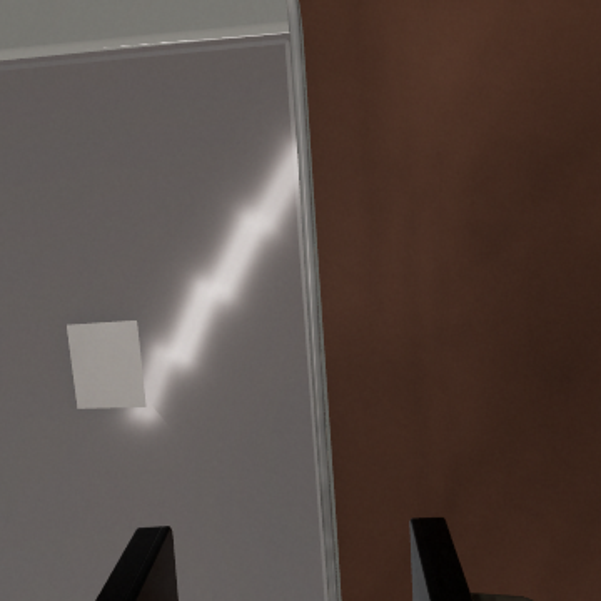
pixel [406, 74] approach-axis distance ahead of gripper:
20.9 cm
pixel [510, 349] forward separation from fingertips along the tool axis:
20.5 cm
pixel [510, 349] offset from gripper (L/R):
Right by 9.2 cm
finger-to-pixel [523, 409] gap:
22.9 cm
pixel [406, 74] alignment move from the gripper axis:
Right by 4.1 cm and up by 12.7 cm
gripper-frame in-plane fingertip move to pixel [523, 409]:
Right by 9.9 cm and down by 2.9 cm
